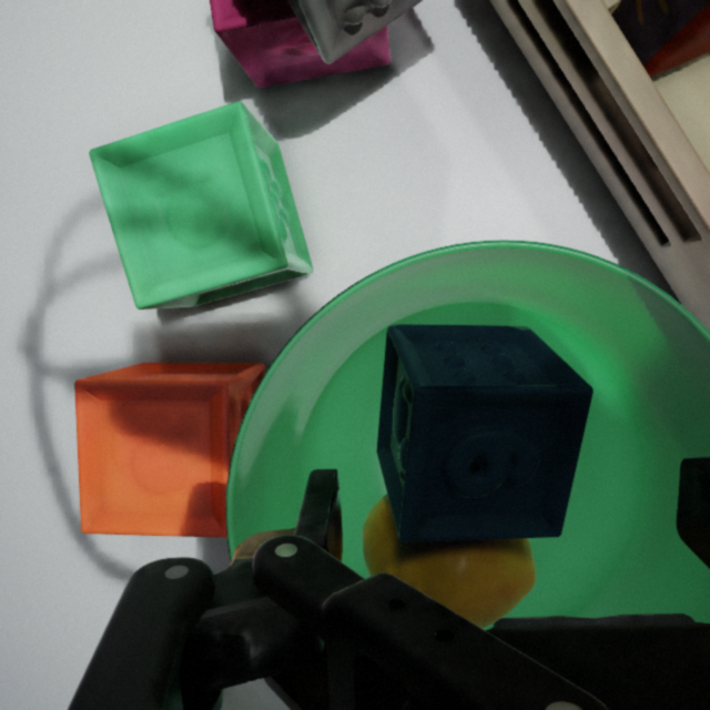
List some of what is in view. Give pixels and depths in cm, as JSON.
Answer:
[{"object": "dark blue block", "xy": [507, 449], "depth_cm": 18.5}, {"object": "green block", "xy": [221, 200], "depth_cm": 20.1}]

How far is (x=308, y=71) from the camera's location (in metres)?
0.238

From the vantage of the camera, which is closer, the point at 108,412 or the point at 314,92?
the point at 108,412

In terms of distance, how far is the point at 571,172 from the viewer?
238mm

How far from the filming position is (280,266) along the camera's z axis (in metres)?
0.198

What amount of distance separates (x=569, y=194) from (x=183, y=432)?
170mm

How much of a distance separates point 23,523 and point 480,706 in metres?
0.265

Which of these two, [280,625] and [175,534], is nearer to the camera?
[280,625]

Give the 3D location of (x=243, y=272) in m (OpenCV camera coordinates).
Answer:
(-0.036, -0.027, 0.200)

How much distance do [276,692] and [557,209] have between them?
0.199 m

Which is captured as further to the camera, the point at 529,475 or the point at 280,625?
the point at 529,475

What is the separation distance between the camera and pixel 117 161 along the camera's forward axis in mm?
202

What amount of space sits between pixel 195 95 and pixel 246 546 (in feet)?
0.638

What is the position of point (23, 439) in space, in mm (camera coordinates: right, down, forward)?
(-146, 37, 271)

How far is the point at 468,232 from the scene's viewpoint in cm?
24.4

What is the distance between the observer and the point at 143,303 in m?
0.204

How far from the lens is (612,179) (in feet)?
0.745

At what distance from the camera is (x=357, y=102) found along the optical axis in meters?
0.243
